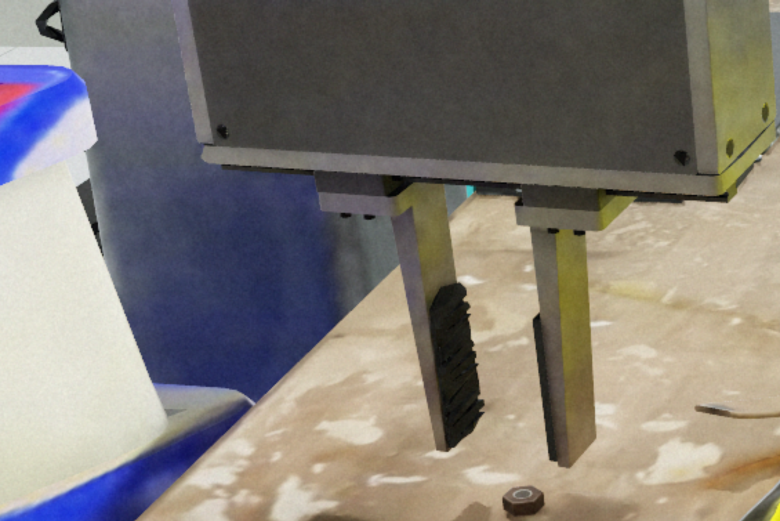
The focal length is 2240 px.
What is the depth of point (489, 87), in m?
0.606
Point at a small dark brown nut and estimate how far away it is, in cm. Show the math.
Pixel: (534, 499)
Opposite edges: (502, 503), (543, 499)
Size in pixels = √((543 - 502)² + (503 - 499)²) = 41 px
Physical size ≈ 1.3 cm
Depth = focal length × physical size / size in pixels = 2240 × 1.3 / 41 = 71.0 cm
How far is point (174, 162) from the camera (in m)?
1.105
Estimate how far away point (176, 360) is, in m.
1.156
